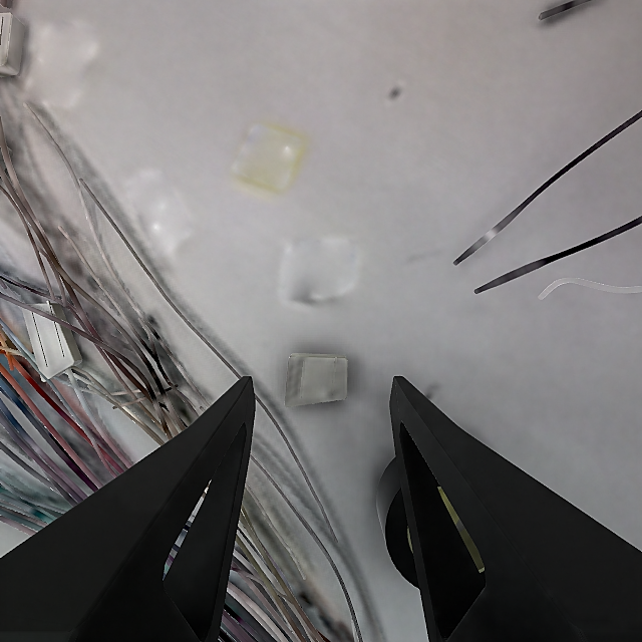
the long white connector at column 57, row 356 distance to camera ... 14.0 cm
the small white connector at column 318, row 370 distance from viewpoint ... 13.8 cm
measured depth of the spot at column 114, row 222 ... 14.3 cm
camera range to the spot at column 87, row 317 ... 14.5 cm
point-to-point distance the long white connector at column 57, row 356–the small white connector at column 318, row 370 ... 11.2 cm
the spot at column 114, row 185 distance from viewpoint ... 14.2 cm
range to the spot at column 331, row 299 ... 14.5 cm
